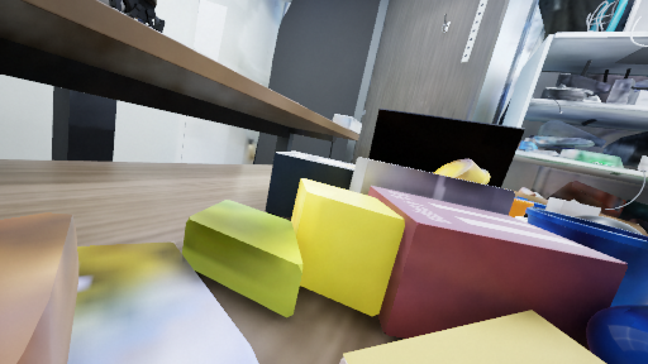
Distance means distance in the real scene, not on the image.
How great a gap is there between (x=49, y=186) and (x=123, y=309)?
13.6cm

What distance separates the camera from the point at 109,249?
0.266ft

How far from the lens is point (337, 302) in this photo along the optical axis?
3.40 inches

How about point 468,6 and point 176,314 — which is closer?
point 176,314

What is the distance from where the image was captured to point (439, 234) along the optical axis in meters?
0.07

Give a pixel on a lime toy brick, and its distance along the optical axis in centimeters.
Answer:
(238,240), 7.8 centimeters

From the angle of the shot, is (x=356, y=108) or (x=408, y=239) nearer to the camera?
(x=408, y=239)

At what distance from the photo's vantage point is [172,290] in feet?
0.23

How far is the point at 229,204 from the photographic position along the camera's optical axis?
111mm

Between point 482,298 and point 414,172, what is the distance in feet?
0.25

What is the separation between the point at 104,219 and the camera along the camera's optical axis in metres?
0.11

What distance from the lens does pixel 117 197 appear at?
137mm

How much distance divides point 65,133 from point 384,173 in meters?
1.28

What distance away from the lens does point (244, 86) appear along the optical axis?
33.8cm

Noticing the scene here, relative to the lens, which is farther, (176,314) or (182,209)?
(182,209)

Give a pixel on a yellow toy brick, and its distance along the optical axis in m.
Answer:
(366, 230), 0.081 m

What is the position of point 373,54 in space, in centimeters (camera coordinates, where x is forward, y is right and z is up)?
(201.2, 45.0, 114.5)

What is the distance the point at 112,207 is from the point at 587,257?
209 mm

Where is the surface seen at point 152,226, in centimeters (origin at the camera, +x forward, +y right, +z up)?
(11.2, -8.6, -2.3)
